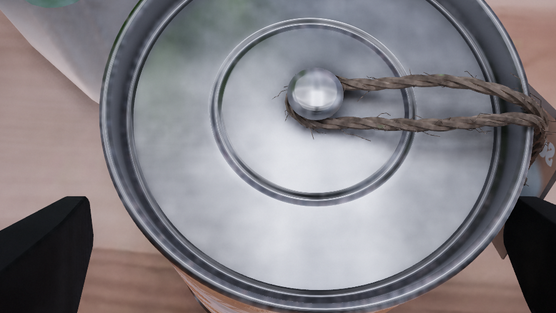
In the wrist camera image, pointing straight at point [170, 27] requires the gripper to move up.
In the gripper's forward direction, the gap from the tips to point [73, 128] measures 3.5 inches.
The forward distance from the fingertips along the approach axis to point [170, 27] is 0.6 inches.
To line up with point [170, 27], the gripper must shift left.
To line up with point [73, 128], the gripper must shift left.
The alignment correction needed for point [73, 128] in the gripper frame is 2.7 inches to the left and 0.5 inches down.
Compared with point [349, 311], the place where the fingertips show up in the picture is higher.
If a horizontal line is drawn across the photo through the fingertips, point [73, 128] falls above it.
